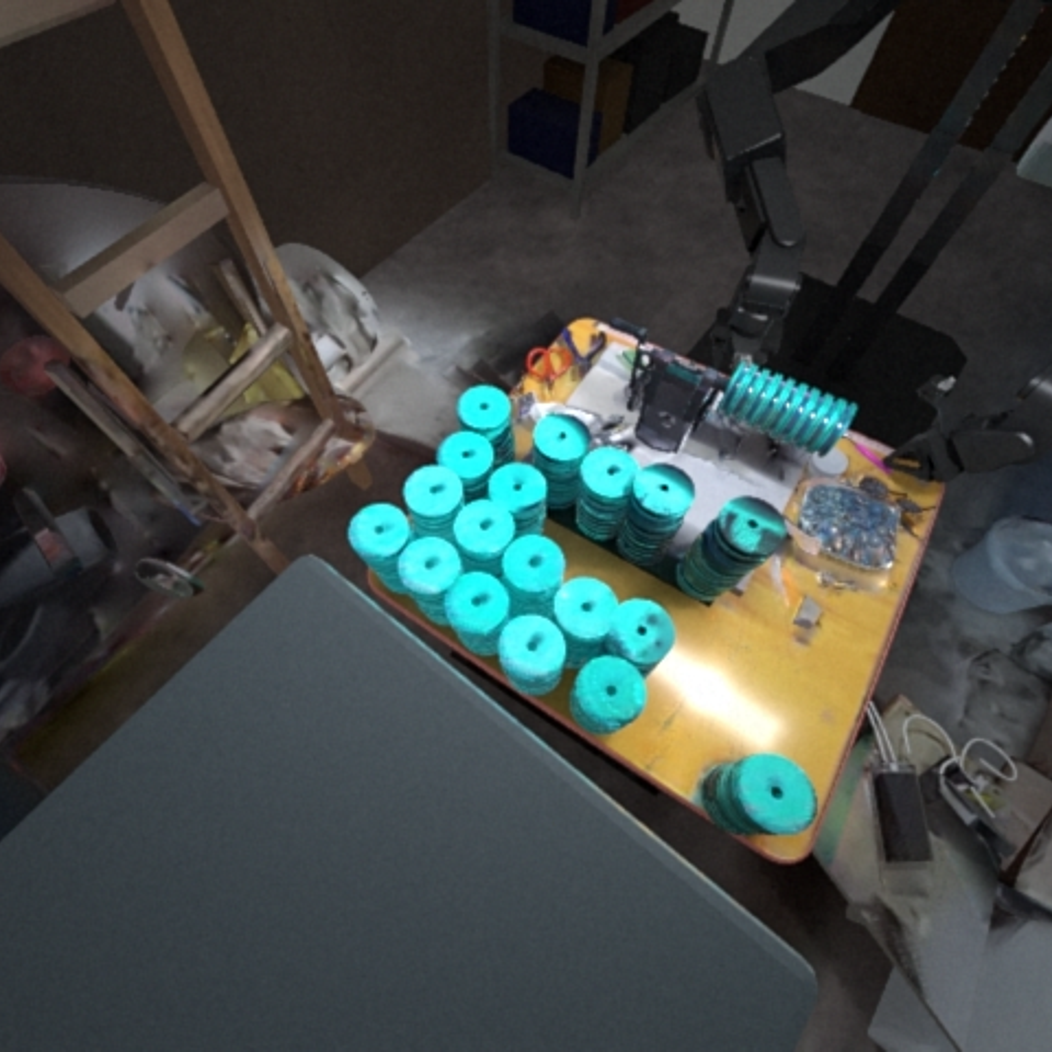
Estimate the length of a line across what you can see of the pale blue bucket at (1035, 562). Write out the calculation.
Real span: about 22.2 cm
Edge pixels: (1017, 515), (1030, 607)
Span in the image = sqrt((1030 - 1017)^2 + (607 - 515)^2) = 93 px
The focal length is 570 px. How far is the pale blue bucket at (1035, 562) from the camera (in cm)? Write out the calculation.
Depth = focal length * real span / span in the image = 570 * 22.2 / 93 = 136.1 cm
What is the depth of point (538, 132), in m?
2.133
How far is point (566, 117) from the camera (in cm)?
208.5
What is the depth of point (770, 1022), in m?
0.332
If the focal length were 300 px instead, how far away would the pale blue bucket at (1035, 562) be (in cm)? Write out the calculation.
Depth = focal length * real span / span in the image = 300 * 22.2 / 93 = 71.6 cm
